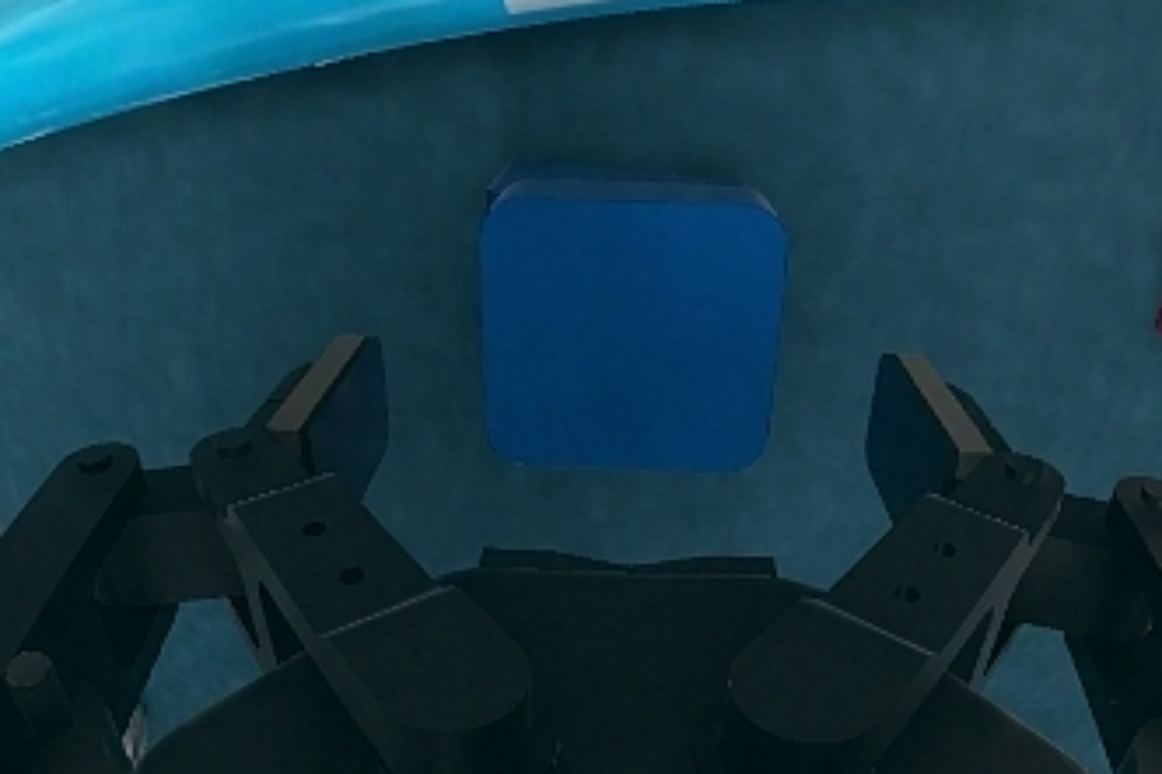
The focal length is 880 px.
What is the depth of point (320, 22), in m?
0.172
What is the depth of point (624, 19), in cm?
20.9
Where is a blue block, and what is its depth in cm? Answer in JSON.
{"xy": [586, 285], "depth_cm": 17.8}
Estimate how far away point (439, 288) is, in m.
0.240
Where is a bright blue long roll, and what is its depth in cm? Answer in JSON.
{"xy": [71, 47], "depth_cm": 16.9}
